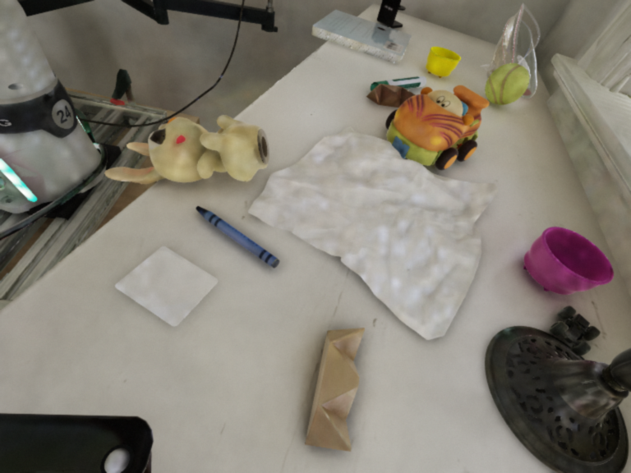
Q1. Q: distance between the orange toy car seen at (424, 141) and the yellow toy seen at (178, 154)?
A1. approximately 24.7 cm

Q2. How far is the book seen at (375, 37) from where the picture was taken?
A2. approximately 57.5 cm

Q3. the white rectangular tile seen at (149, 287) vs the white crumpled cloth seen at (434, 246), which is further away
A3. the white crumpled cloth

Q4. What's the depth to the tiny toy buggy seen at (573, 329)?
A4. approximately 22.1 cm

